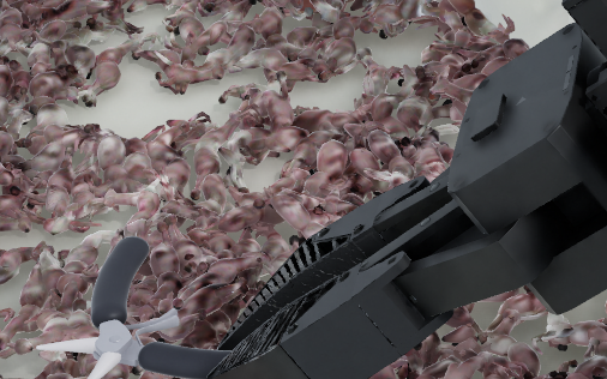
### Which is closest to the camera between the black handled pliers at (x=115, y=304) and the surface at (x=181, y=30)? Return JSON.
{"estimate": "black handled pliers at (x=115, y=304)"}

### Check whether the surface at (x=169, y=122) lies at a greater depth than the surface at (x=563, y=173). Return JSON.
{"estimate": true}

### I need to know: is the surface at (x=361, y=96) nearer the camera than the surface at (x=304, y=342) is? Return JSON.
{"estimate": false}

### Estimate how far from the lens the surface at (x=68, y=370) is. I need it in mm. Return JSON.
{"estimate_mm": 1112}

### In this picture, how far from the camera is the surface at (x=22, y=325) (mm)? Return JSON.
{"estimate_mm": 1142}

